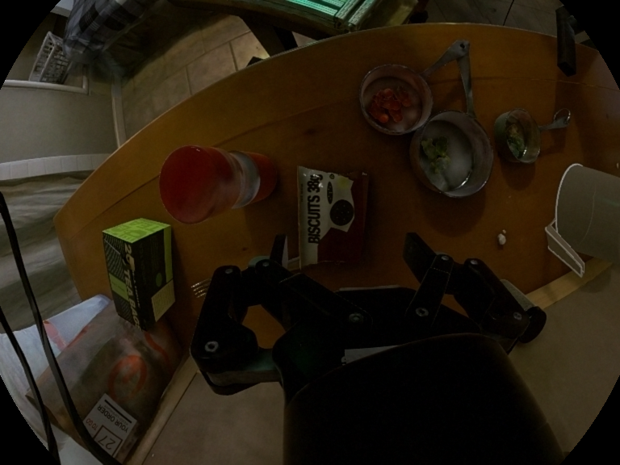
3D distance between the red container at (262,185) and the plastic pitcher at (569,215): 0.394 metres
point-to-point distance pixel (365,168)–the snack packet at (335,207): 0.059 metres
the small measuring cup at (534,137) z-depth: 0.174 metres
